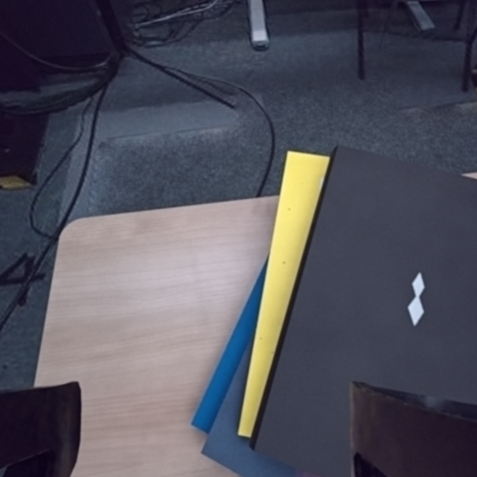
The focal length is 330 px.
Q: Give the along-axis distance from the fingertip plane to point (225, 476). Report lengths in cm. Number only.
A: 18.9
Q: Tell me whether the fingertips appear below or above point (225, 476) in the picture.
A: above
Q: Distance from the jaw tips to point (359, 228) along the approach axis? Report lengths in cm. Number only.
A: 17.0
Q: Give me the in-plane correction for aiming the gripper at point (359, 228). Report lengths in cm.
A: right: 7.7, then up: 3.4
